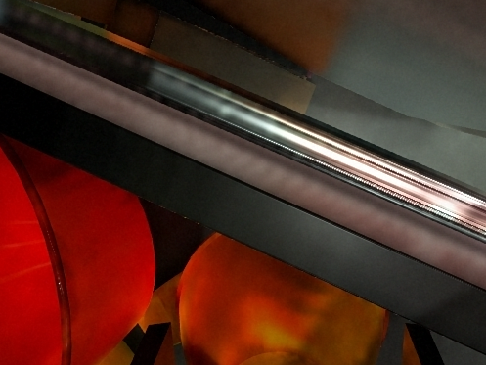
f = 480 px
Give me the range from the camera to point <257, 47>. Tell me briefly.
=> 41.0 centimetres.
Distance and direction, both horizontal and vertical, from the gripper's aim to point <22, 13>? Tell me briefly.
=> Adjust 8.1 centimetres to the left and 10.1 centimetres up.
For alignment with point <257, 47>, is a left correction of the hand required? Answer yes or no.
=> yes
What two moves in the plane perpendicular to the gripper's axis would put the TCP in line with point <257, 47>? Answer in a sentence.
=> It's 2.8 centimetres to the left and 7.2 centimetres up in the gripper's frame.
